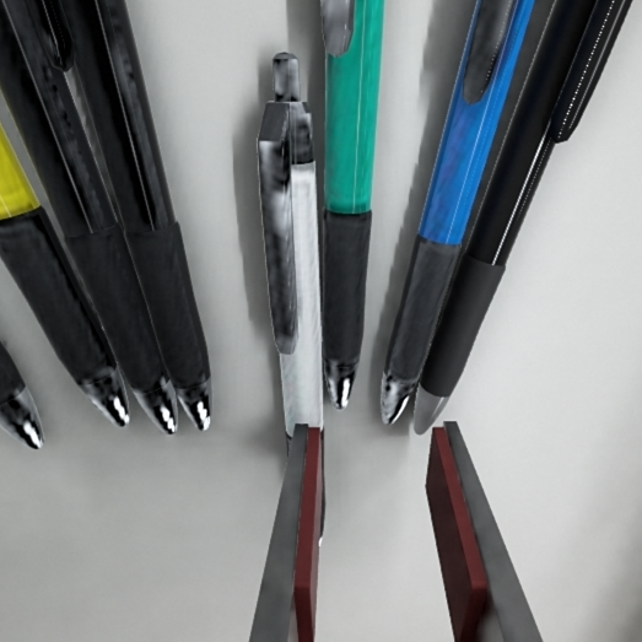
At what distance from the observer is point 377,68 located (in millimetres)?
83

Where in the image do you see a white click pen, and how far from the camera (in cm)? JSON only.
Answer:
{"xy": [284, 183], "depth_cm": 8.5}

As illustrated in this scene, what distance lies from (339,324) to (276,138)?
0.143 ft

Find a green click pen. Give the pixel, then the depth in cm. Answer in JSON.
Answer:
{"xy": [352, 61], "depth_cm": 8.0}

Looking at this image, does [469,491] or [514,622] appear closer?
[514,622]

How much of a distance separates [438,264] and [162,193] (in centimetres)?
6.0

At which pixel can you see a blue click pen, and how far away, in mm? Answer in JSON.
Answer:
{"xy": [486, 36], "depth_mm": 78}

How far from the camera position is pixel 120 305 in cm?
9.7

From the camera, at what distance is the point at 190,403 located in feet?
0.369

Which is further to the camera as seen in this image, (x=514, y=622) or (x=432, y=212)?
(x=432, y=212)

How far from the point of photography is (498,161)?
0.098 meters

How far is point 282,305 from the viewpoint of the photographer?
98 mm

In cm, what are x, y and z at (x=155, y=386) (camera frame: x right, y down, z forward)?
(-3.8, 1.5, 10.8)

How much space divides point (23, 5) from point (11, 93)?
0.014 meters

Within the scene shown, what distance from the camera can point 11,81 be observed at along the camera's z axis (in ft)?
0.249

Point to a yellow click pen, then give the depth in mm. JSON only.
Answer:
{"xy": [74, 317], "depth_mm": 98}

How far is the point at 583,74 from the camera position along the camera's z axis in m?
0.082

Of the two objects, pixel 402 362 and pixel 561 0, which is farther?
pixel 402 362

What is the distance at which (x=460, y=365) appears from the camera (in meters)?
0.117

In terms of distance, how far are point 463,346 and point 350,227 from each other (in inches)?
1.74

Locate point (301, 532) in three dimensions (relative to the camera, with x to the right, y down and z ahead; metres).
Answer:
(-0.004, 0.042, 0.093)
